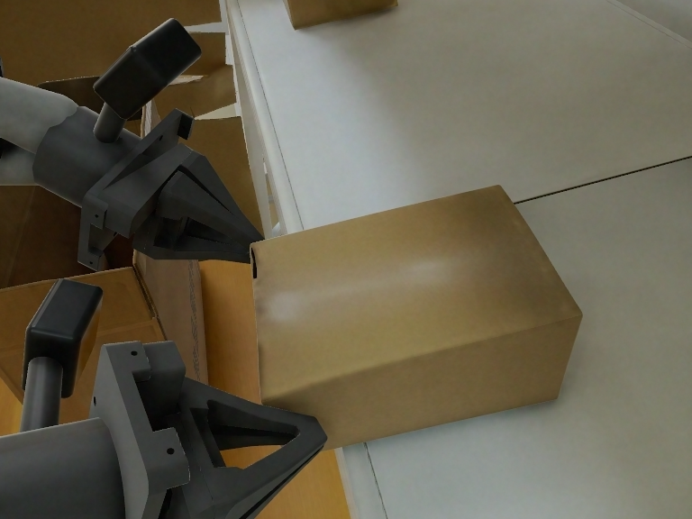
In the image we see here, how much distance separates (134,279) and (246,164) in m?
0.779

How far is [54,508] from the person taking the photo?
171 millimetres

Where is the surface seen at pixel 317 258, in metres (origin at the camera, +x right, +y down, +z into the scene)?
(-0.017, -0.001, 0.319)

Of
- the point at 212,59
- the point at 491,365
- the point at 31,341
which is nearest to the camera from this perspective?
the point at 31,341

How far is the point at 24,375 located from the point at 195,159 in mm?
151

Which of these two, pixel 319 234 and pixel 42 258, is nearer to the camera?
pixel 319 234

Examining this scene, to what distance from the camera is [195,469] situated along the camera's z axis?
0.656ft

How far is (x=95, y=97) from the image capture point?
0.636 metres

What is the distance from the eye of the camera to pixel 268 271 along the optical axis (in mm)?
317

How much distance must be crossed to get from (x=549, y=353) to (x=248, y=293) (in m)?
0.595

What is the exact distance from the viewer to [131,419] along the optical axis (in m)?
0.177

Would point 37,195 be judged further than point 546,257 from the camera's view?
Yes

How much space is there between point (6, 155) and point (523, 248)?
0.310m

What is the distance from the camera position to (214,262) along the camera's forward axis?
2.857ft

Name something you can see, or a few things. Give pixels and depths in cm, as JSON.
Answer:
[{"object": "small sealed brown carton", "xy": [391, 354], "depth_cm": 26.7}]

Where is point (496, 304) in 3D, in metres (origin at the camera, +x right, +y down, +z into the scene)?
(0.079, 0.023, 0.280)

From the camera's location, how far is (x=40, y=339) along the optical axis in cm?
23.3

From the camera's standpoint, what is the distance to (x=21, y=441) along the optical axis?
0.184 meters
